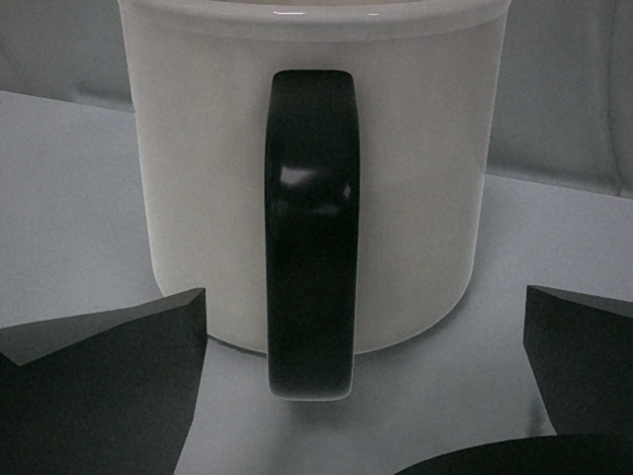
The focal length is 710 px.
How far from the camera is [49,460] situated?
60 millimetres

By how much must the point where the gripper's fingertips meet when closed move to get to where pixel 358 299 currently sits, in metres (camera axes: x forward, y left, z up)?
(0.049, -0.002, 0.000)

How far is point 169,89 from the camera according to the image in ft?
0.483

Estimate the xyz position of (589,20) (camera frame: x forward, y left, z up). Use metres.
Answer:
(0.238, -0.092, 0.073)

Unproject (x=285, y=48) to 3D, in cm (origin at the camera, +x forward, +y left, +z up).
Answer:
(13.2, 0.6, 3.5)

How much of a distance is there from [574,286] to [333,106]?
0.372ft

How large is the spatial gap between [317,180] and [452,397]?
0.241ft

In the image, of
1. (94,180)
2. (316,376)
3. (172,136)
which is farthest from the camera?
(94,180)

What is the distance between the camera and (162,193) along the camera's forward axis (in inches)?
6.48

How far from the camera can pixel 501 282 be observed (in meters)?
0.205

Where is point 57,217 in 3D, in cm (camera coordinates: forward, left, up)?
(23.8, 8.7, 0.7)

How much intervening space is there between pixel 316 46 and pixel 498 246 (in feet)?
0.377

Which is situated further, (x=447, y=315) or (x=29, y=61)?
(x=29, y=61)

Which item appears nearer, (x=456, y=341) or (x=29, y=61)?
(x=456, y=341)

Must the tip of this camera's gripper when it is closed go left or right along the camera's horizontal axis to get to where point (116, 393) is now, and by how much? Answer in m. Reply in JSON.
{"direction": "left", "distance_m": 0.028}

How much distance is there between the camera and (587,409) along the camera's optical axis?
0.089 metres

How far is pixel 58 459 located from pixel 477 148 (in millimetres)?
124

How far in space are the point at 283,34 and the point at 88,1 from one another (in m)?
0.216

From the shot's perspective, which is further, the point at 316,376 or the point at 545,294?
the point at 316,376

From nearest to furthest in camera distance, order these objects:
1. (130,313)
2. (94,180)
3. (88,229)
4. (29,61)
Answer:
(130,313)
(88,229)
(94,180)
(29,61)

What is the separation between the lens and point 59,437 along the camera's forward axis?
6.2 centimetres

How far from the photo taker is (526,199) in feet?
0.829

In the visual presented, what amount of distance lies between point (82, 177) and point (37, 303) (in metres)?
0.083

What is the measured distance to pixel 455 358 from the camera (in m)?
0.175

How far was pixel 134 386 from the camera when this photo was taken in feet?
0.256

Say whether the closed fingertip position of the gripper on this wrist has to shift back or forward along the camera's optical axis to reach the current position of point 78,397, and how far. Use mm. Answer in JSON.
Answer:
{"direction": "back", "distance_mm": 47}

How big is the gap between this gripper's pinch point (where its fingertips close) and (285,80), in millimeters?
49
